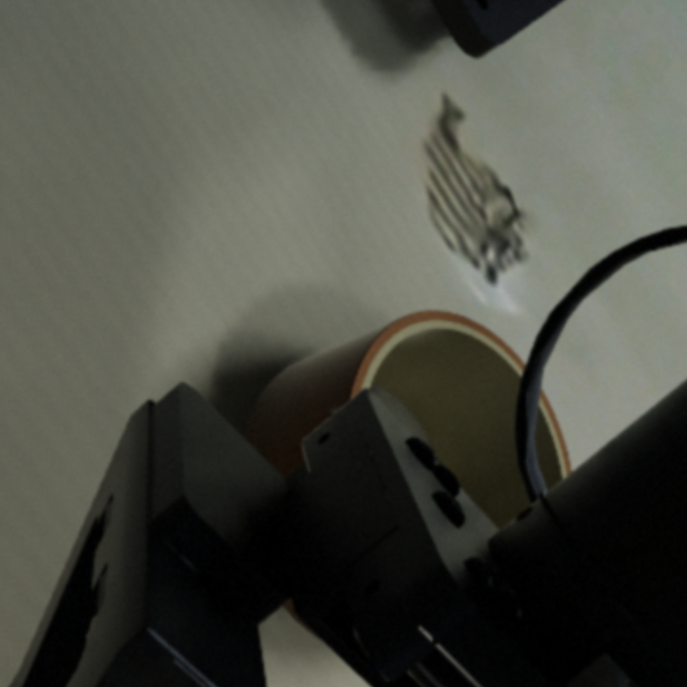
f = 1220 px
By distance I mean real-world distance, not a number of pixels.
I'm wondering how far the spot at pixel [169, 659] is from the spot at pixel [364, 611].
Straight line: 0.9 in.

Which of these two is further from the camera: the spot at pixel [368, 569], the spot at pixel [452, 381]?
The spot at pixel [452, 381] is deeper.

Need to know how much deeper the spot at pixel [450, 354] is than the spot at pixel [169, 659].
8.5 in.

Which is farther away in this picture, the spot at pixel [125, 668] or the spot at pixel [630, 668]?
Probably the spot at pixel [630, 668].

